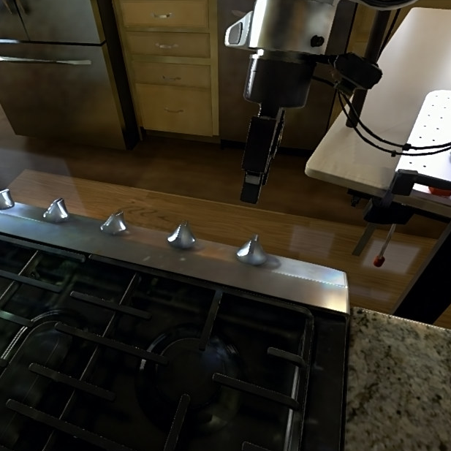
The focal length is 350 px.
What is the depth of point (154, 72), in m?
2.017
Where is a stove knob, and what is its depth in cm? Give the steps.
Position in the image: (255, 250)
Edges: (237, 257), (261, 246)
Apparent span = √((261 - 237)² + (257 - 246)²) = 26 px
Real span ≈ 4.1 cm
Depth = focal length · real span / apparent span = 350 · 4.1 / 26 = 55.2 cm
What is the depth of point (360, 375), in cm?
42.2
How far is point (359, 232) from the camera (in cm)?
172.9
